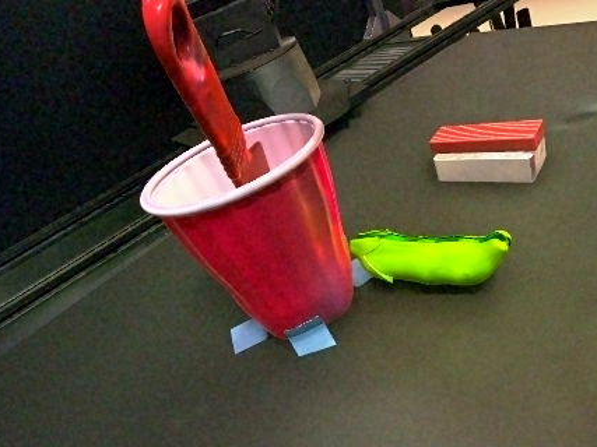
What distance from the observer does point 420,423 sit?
18.3 cm

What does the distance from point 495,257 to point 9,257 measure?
1.856ft

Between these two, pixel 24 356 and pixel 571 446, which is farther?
pixel 24 356

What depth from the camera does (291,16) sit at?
71.0 cm

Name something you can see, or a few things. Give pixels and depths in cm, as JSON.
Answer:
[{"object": "red plastic party cup", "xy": [245, 246], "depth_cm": 19.9}, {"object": "red utensil", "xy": [229, 151], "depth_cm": 16.4}]

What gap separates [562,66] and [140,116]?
0.554 meters

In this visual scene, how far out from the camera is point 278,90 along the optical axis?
1.542ft

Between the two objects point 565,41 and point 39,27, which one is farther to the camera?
point 39,27

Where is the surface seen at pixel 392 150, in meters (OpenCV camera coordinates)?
(0.090, -0.071, 0.405)

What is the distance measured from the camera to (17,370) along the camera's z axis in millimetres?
348

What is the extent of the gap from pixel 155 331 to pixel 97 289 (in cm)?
12.6

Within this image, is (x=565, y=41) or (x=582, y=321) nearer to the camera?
(x=582, y=321)

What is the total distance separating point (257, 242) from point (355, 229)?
138 millimetres

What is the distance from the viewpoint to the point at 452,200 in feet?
0.993

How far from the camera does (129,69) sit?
619mm

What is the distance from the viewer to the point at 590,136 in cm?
29.9

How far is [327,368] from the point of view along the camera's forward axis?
227mm

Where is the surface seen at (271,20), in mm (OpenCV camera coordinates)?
(-29, -225, 472)
